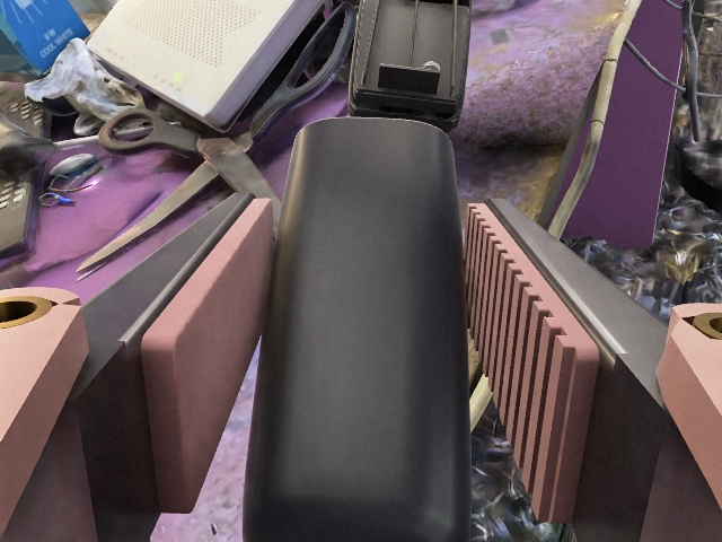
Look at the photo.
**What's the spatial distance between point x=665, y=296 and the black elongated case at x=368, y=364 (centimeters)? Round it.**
approximately 145cm

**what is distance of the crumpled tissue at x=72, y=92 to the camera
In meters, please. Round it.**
approximately 0.44m

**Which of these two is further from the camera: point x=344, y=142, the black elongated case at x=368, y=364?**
point x=344, y=142

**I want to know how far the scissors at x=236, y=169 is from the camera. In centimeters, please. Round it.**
approximately 36cm

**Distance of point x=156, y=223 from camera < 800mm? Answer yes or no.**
yes

